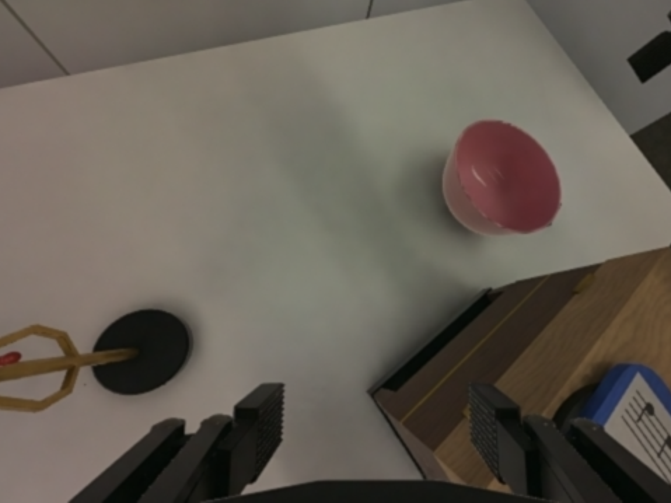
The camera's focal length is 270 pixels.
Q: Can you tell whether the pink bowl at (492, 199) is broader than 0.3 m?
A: No.
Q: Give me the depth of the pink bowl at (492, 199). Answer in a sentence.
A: The pink bowl at (492, 199) is at a depth of 0.389 m.
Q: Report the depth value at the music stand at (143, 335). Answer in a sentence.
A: From the look of it, the music stand at (143, 335) is 0.234 m from the camera.
